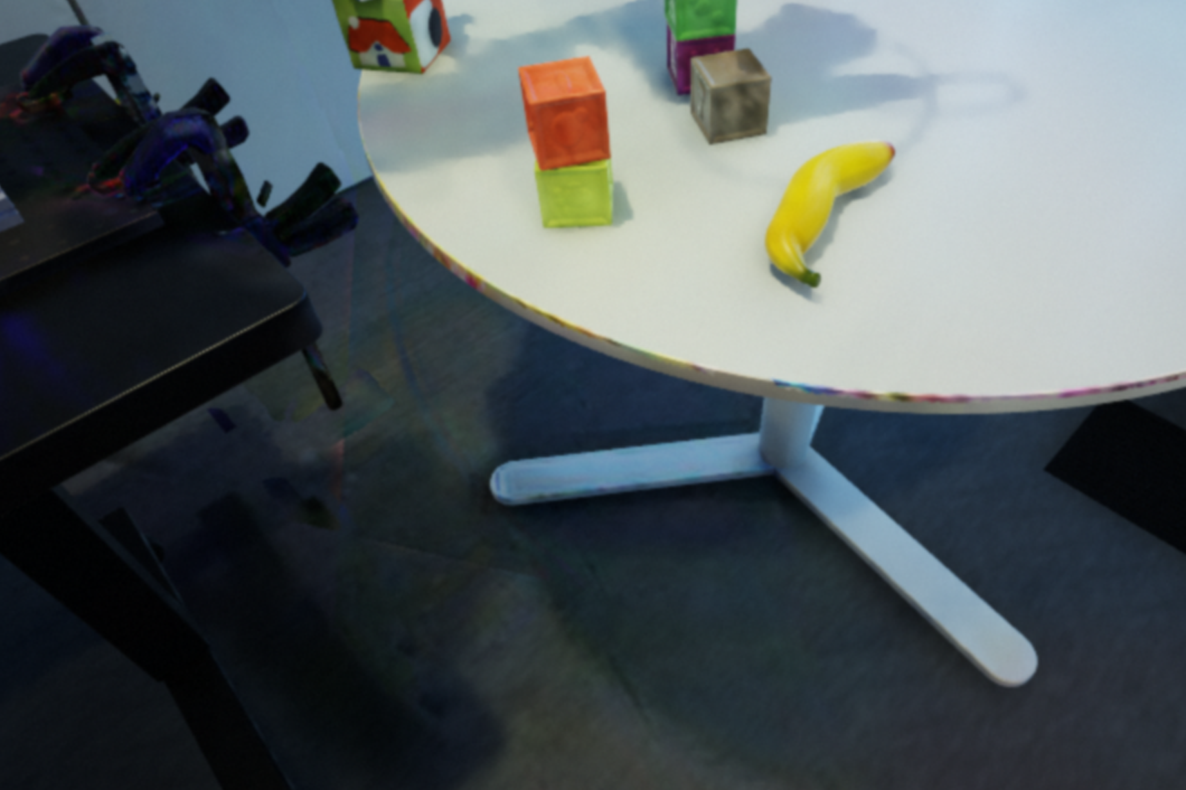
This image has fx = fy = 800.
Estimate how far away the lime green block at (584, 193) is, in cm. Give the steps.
Actual size ≈ 5.6 cm
Edges: (536, 193), (612, 193)
Apparent size = 612 - 536 = 76 px
Distance = focal length · actual size / apparent size = 800 · 5.6 / 76 = 58.9 cm
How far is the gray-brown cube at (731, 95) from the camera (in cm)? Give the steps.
Actual size ≈ 7.7 cm
Edges: (731, 50), (731, 140)
Apparent size = 140 - 50 = 90 px
Distance = focal length · actual size / apparent size = 800 · 7.7 / 90 = 68.4 cm
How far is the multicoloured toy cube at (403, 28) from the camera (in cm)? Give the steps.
Actual size ≈ 10.5 cm
Edges: (342, 31), (448, 27)
Apparent size = √((448 - 342)² + (31 - 27)²) = 106 px
Distance = focal length · actual size / apparent size = 800 · 10.5 / 106 = 79.2 cm
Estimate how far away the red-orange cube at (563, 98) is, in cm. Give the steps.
Actual size ≈ 7.4 cm
Edges: (558, 61), (574, 164)
Apparent size = √((574 - 558)² + (164 - 61)²) = 104 px
Distance = focal length · actual size / apparent size = 800 · 7.4 / 104 = 56.9 cm
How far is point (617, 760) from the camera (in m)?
1.059
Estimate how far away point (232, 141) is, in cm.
85.9
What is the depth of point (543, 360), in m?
1.551
